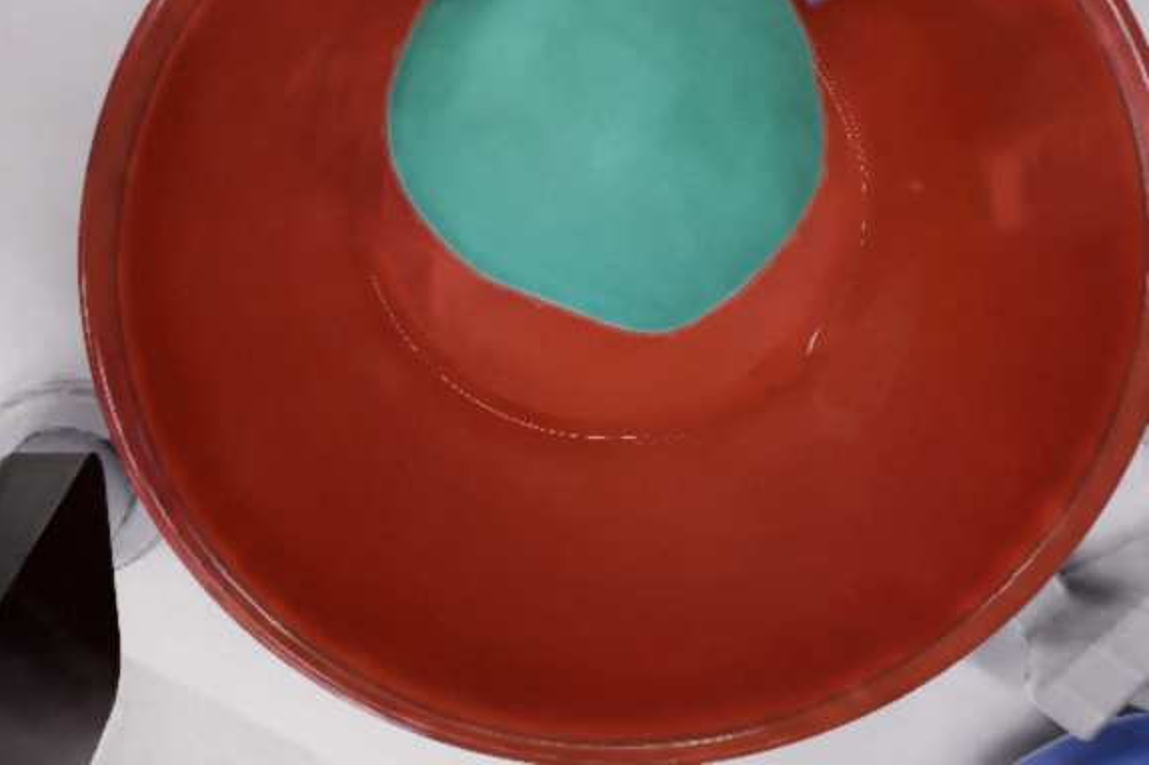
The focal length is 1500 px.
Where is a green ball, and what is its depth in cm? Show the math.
Pixel: (567, 31)
Endpoints: (416, 11), (812, 209)
Size in pixels = √((812 - 416)² + (209 - 11)²) = 443 px
Physical size ≈ 6.4 cm
Distance = focal length × physical size / size in pixels = 1500 × 6.4 / 443 = 21.7 cm
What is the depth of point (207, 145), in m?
0.23
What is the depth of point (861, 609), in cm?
24.8
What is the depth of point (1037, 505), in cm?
23.3
